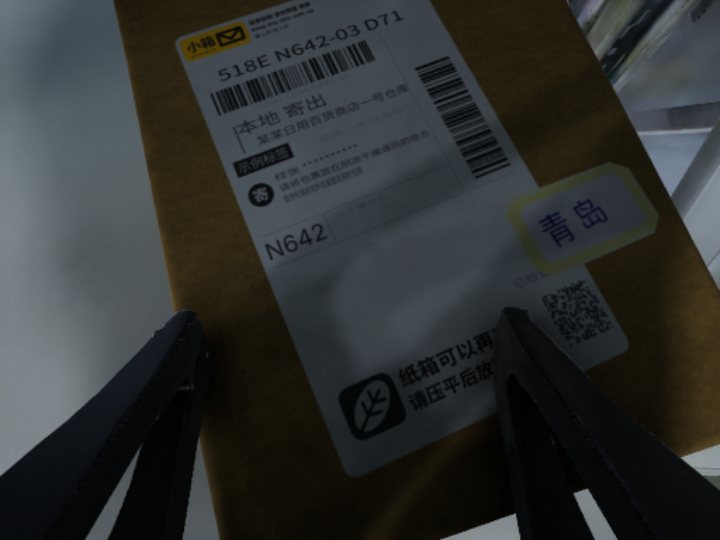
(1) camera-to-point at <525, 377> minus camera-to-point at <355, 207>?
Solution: -3.1 cm
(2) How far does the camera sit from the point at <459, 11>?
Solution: 13.5 cm
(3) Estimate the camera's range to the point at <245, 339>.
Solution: 10.7 cm
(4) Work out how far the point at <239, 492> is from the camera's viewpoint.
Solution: 9.8 cm
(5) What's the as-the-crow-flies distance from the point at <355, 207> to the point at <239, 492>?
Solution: 7.2 cm
